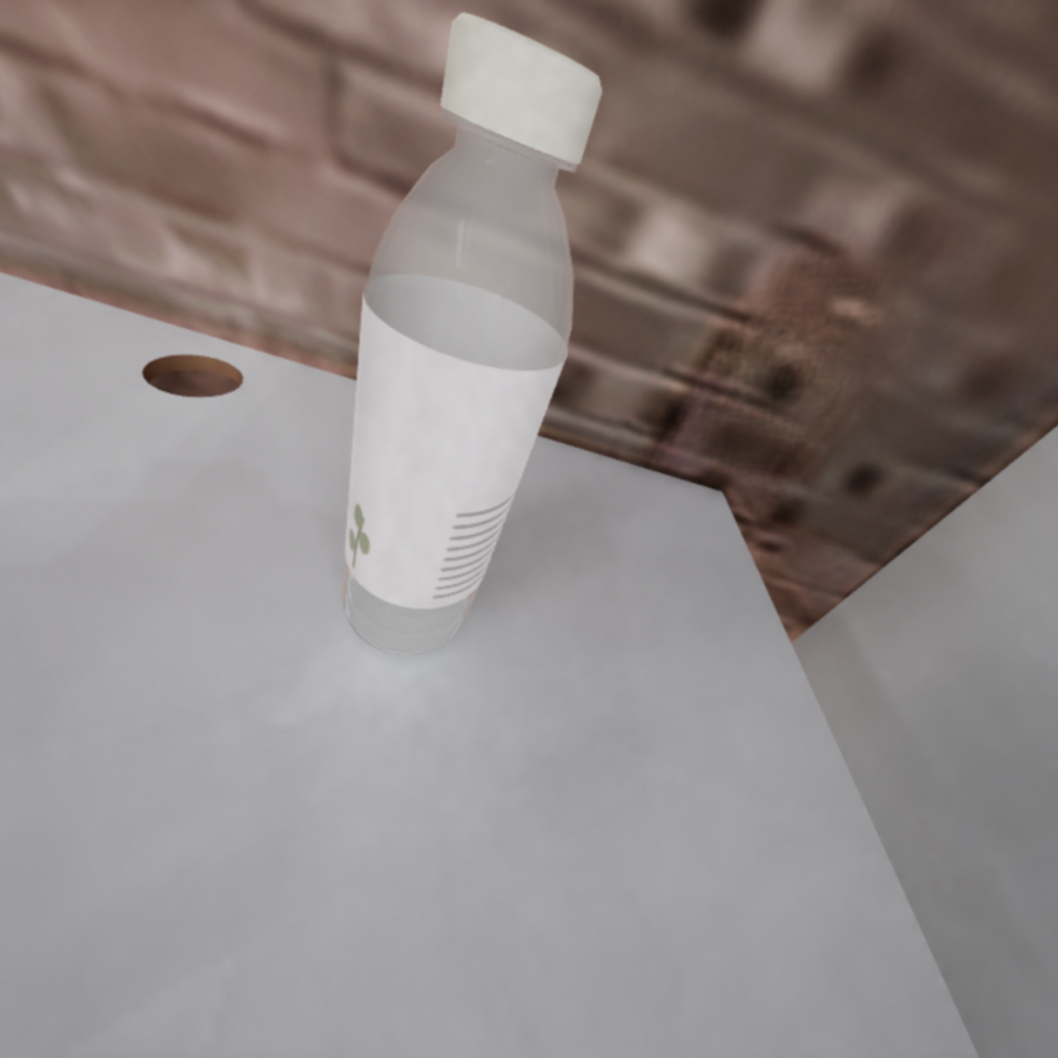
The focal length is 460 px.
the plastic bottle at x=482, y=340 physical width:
62 millimeters.
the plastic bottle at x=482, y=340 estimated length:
198 millimeters.
